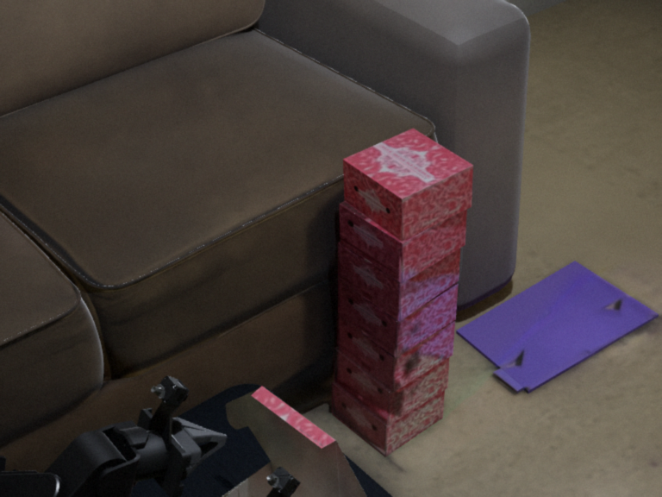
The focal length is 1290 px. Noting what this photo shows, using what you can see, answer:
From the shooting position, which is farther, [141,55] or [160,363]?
[141,55]

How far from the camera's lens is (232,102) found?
2221mm

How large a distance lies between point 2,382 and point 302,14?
3.257ft

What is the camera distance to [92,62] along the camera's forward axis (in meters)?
2.278

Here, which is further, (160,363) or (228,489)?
(160,363)

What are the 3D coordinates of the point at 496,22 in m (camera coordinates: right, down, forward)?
(0.279, -0.381, 2.166)

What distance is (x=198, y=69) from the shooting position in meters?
2.326

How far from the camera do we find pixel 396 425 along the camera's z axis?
2189 mm

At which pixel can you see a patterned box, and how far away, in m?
(433, 191), 1.911 m

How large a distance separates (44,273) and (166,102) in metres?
0.482

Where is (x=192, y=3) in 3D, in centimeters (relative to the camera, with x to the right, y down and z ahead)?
(-25.3, -44.6, 235.2)

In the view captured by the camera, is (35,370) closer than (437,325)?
Yes

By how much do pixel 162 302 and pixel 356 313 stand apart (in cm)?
35.5

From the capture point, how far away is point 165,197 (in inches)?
78.45

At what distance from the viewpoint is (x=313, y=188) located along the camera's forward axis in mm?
2031

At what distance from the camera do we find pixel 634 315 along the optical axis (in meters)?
2.484

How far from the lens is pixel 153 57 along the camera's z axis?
7.766 ft

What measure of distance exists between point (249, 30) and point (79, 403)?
0.904 m
